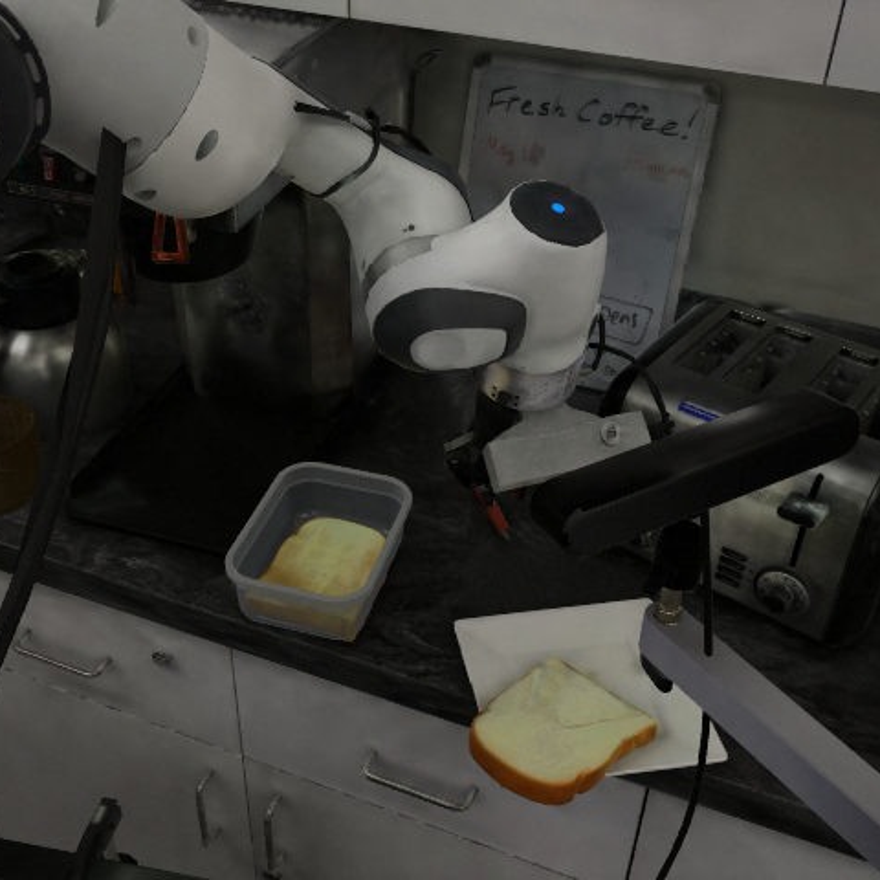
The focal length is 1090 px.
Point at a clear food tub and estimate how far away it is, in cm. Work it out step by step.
Position in the image: (285, 514)
Edges: (251, 516), (384, 576)
Span in pixels = sqrt((384 - 251)^2 + (576 - 516)^2) = 146 px
Physical span ≈ 13.4 cm
Distance from the camera = focal length * physical span / span in pixels = 1090 * 13.4 / 146 = 100.0 cm
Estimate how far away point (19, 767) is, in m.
1.317
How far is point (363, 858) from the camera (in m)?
1.133
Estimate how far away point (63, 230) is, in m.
1.614
